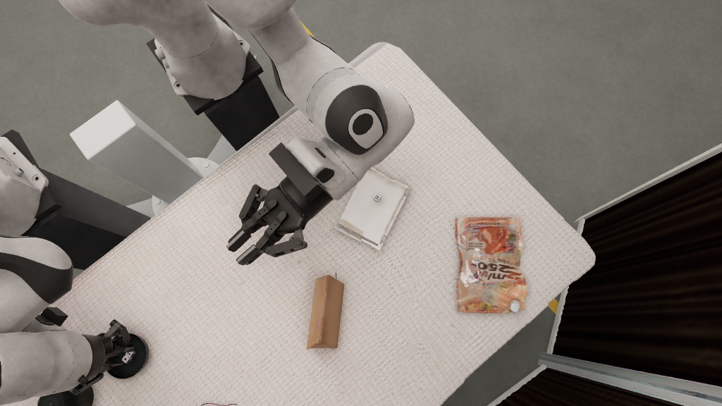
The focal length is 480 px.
The brown cardboard box at pixel (326,284) has a depth from the camera of 83 cm.
The orange spout pouch at pixel (486,240) sits 91 cm from the camera.
Seen from the camera, the white plastic tray at pixel (375,225) lies at a depth of 94 cm.
The depth of the spot at (178,328) is 91 cm.
In this photo, of the spot at (185,299) and the spot at (32,313), the one closer to the camera is the spot at (32,313).
Of the spot at (640,330) and the spot at (326,168), the more remote from the camera is the spot at (640,330).
Behind the spot at (639,200), at a greater camera distance, sits the spot at (412,25), by 62 cm.
Measured point to point, the white plastic tray at pixel (375,225) and the brown cardboard box at pixel (326,284) are 17 cm apart.
